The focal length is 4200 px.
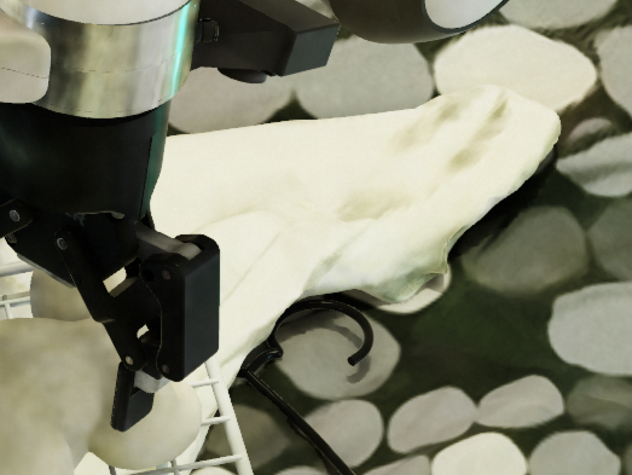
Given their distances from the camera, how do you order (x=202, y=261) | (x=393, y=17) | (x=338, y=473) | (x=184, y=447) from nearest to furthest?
(x=393, y=17)
(x=202, y=261)
(x=184, y=447)
(x=338, y=473)

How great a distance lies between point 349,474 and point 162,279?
0.65 meters

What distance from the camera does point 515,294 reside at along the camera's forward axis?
2469 mm

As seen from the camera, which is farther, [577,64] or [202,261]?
[577,64]

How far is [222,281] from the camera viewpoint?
239.9 centimetres

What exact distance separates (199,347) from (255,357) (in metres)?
0.69

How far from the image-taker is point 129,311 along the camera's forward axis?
173.4 cm

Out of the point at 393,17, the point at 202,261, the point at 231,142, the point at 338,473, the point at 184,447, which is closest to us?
the point at 393,17

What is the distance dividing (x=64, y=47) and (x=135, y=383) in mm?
180

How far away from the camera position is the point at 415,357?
7.981 feet

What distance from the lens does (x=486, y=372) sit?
2417 millimetres

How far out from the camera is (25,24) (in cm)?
163.4

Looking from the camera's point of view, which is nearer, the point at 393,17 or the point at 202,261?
the point at 393,17

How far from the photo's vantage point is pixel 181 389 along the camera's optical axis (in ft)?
6.07

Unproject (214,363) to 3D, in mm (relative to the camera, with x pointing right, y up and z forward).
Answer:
(-46, -57, 1896)

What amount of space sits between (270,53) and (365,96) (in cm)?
86.5

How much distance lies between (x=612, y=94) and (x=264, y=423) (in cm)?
37.3

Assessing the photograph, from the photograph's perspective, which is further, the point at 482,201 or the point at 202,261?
the point at 482,201

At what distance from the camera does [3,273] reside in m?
1.93

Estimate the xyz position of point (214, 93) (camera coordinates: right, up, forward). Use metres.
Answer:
(-0.062, 0.088, 2.566)

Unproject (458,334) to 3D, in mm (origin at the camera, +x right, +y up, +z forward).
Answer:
(83, -56, 2449)

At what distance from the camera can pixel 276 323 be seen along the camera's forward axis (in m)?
2.42

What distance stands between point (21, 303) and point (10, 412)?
0.18 m
